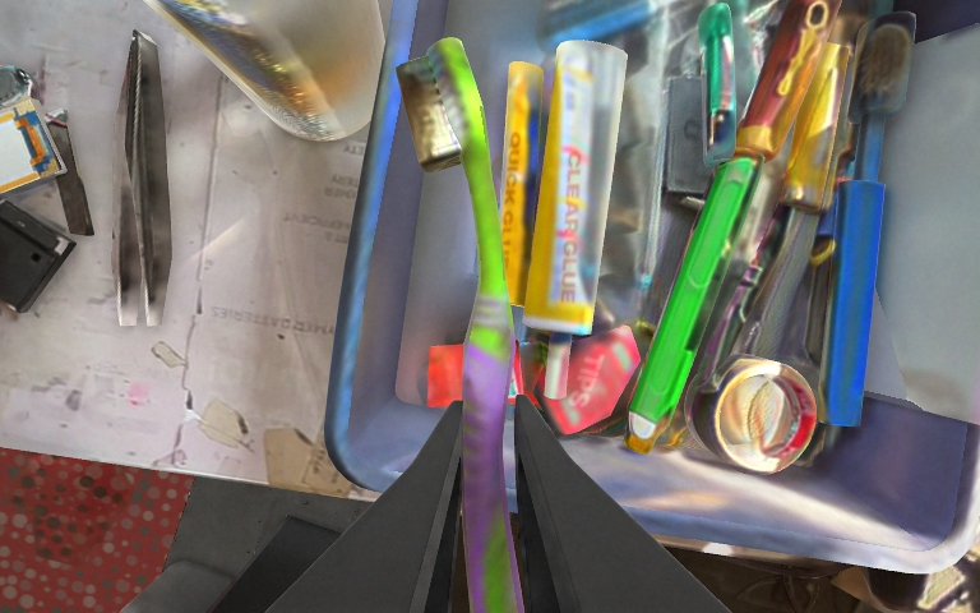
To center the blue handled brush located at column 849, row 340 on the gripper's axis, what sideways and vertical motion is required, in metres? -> The in-plane displacement from the gripper axis to the blue handled brush located at column 849, row 340 amounts to 0.169 m to the right and 0.024 m down.
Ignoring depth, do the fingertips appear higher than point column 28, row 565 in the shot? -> Yes.
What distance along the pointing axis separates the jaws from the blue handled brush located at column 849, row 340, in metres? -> Approximately 0.069 m.
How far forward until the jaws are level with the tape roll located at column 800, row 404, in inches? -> Approx. 2.3 in.
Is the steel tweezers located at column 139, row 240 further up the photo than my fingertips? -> Yes.
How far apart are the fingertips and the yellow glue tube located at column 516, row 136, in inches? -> My estimate: 4.9 in.
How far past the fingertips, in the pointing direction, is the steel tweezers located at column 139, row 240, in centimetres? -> 10.5 cm in the pointing direction.
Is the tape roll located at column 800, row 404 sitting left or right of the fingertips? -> That's right.
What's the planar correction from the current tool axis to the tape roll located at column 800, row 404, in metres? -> Shift 0.149 m to the right and 0.053 m down.
